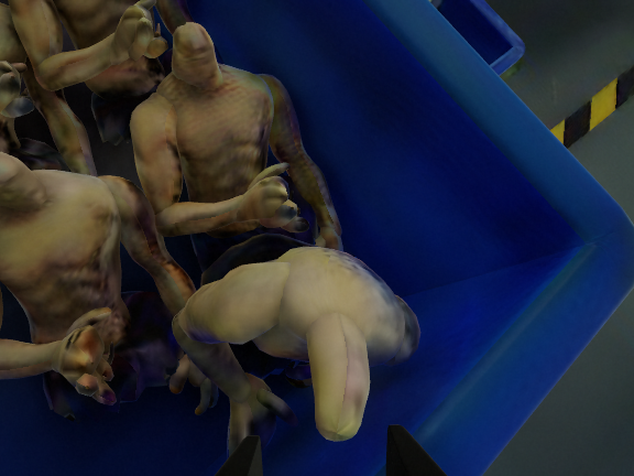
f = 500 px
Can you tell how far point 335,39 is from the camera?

Approximately 19.1 cm

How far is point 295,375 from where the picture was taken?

Approximately 23.1 cm

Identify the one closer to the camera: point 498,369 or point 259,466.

Point 259,466

